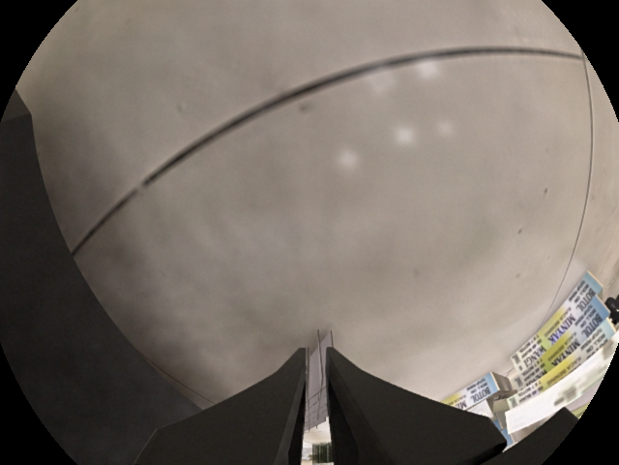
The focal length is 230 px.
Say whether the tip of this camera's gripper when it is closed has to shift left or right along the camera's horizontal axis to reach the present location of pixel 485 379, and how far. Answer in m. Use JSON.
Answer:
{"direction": "right", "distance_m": 0.226}

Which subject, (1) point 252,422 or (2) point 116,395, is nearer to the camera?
(1) point 252,422

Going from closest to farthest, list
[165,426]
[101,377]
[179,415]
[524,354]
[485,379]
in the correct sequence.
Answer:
[165,426] → [101,377] → [179,415] → [524,354] → [485,379]

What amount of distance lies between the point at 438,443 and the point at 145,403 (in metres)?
0.116

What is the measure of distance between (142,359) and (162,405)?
30mm

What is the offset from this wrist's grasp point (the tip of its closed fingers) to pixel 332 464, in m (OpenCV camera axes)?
(0.043, 0.415, 0.196)

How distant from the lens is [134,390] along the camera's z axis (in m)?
0.061

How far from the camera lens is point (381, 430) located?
2.4 cm

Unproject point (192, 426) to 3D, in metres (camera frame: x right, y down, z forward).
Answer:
(-0.018, 0.030, 0.023)

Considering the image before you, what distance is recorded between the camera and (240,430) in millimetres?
25

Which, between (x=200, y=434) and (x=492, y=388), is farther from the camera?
(x=492, y=388)

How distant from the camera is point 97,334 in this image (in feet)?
0.166

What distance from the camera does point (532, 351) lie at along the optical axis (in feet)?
0.482

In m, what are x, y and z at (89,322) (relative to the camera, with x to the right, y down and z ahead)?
(-0.078, 0.032, 0.049)

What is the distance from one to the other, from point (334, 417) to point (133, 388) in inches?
3.37

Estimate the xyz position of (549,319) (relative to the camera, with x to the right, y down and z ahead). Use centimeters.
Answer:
(28.2, 10.1, 14.2)

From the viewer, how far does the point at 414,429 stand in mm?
23

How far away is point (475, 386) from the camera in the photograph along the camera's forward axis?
19.2cm

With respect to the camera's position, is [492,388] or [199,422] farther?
[492,388]

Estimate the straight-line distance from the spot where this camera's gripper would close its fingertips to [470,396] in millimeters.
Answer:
281

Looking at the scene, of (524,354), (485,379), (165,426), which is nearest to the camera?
(165,426)

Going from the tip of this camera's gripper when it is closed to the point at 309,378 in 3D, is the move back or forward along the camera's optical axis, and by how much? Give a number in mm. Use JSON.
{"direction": "forward", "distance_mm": 31}

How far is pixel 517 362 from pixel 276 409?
1.036 ft

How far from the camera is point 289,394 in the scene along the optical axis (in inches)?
1.59

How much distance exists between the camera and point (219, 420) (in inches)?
1.04

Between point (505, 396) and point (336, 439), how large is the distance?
1.127ft
